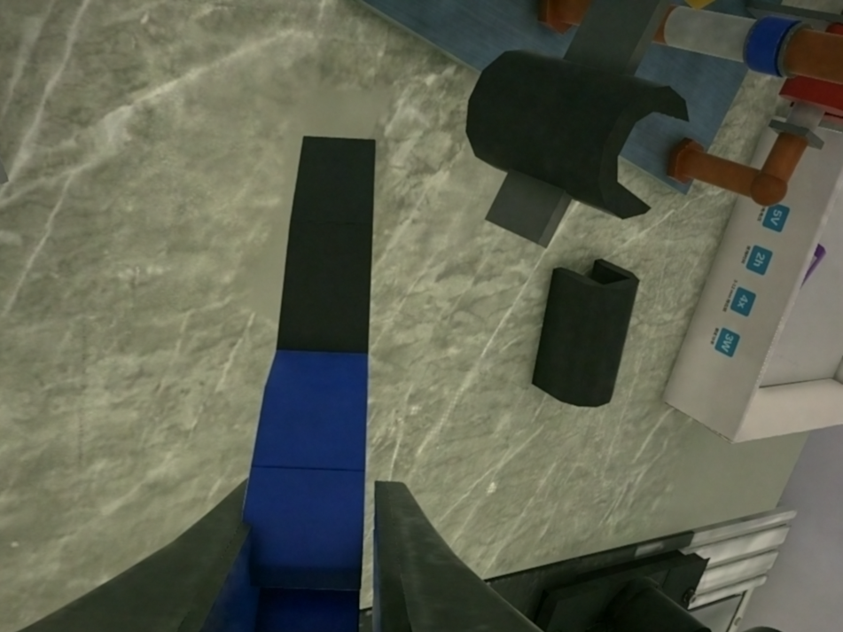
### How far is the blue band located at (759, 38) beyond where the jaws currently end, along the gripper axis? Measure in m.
0.234m

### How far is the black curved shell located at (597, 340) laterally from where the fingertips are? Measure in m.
0.128m to the right

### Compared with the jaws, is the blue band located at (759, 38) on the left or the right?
right

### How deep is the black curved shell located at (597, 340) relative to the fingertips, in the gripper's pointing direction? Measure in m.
0.272m

